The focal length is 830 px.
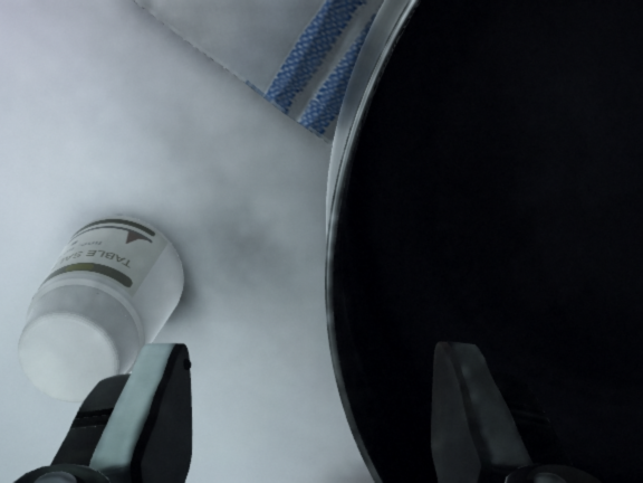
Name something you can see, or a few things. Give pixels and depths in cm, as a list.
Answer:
- small white bottle (132, 268): 26.5 cm

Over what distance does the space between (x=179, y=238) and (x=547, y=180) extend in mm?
130

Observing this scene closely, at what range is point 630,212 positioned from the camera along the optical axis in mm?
284

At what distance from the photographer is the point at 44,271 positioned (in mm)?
304

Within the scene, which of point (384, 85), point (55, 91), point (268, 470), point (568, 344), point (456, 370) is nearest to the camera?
point (456, 370)

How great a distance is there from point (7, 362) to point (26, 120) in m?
0.096

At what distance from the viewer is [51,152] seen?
28.9 centimetres

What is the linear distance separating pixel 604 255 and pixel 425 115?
0.081 meters

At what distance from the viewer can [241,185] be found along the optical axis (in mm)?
292

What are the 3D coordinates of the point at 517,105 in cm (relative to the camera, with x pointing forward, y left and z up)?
(27.1, -6.4, 4.4)

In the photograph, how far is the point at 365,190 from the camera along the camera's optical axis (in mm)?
270

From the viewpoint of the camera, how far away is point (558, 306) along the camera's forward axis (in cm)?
29.7

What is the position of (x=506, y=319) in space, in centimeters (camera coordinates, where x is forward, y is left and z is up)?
(29.9, -6.6, -2.8)

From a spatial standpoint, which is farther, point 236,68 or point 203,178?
point 203,178

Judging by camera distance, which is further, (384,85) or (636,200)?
(636,200)

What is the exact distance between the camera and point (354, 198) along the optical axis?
0.267 meters

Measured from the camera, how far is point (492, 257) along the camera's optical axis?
29.0 centimetres
